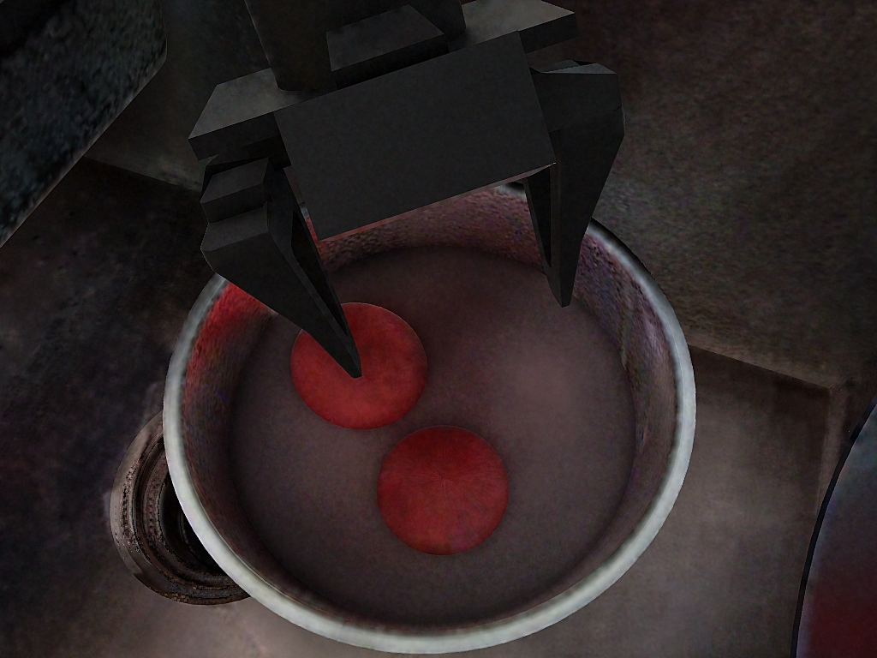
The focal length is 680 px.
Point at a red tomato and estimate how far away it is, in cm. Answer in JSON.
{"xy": [456, 488], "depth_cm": 29.4}
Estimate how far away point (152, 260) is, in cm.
43.2
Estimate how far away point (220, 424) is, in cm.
31.8
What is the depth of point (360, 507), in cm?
30.4
